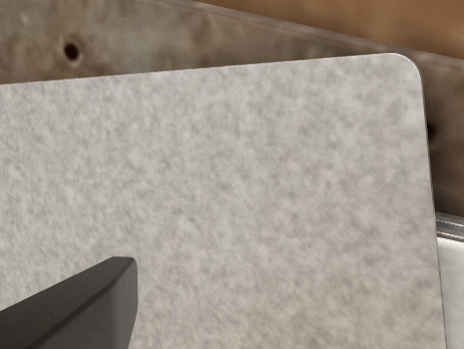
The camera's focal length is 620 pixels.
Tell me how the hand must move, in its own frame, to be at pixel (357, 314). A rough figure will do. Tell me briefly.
1 cm right, 2 cm down and 3 cm forward in the hand's frame.
